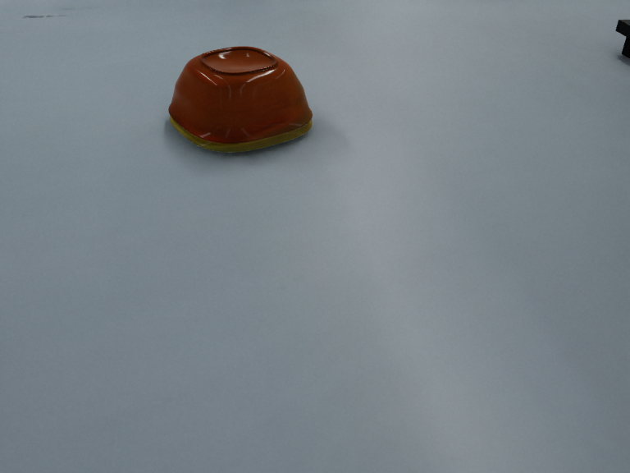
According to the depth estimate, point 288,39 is sixty-six centimetres from the camera.
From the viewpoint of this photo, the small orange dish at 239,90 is forty-four centimetres away.
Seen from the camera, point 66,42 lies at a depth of sixty-three centimetres.
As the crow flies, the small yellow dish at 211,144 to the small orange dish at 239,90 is four centimetres.
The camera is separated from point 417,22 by seventy-two centimetres.
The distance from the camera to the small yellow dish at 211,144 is forty-five centimetres.
